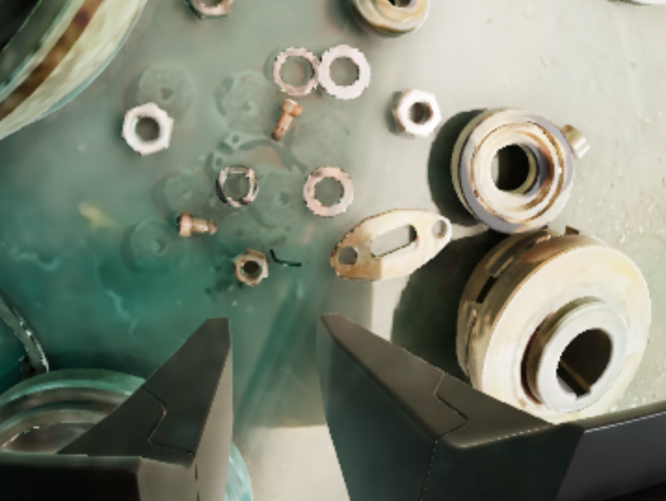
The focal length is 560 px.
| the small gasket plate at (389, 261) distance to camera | 15.8 cm |
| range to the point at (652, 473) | 4.3 cm |
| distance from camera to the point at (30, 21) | 6.0 cm |
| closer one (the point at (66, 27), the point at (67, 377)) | the point at (66, 27) |
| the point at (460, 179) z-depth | 14.7 cm |
